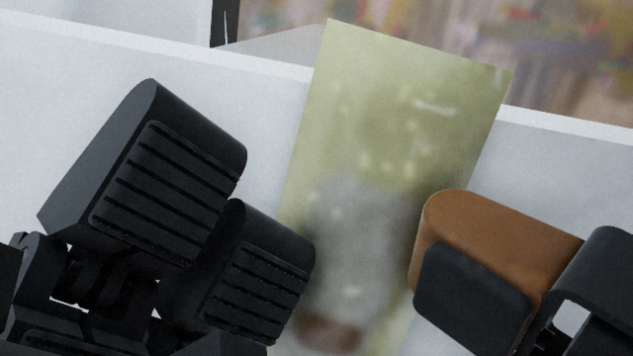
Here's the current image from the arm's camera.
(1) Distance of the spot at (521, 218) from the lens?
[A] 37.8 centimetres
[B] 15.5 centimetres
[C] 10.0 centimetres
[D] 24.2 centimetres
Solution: C
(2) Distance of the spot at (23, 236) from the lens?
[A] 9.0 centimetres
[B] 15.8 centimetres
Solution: A
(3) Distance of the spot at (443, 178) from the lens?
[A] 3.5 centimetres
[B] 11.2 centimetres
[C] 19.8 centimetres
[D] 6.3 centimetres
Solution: B
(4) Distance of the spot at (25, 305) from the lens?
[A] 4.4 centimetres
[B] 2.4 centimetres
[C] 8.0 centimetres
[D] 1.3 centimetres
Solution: C
